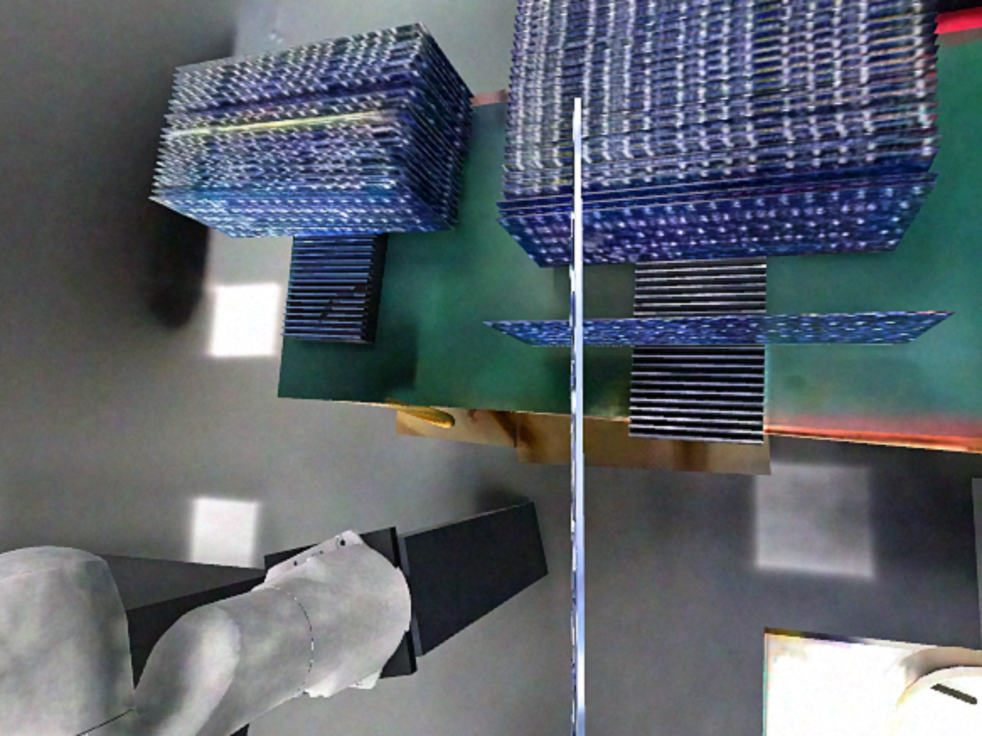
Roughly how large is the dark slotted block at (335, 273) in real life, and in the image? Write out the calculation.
Physical size ≈ 14.9 cm
Endpoints: (327, 341), (341, 234)
Size in the image = √((341 - 327)² + (341 - 234)²) = 108 px
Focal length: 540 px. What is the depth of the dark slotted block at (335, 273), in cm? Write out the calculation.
Distance = focal length · physical size / size in the image = 540 · 14.9 / 108 = 74.5 cm
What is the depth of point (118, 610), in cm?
39.7
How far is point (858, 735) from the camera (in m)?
0.29
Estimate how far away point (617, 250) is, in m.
0.57
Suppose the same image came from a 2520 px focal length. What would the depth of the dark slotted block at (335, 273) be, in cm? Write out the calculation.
Distance = focal length · physical size / size in the image = 2520 · 14.9 / 108 = 347.7 cm
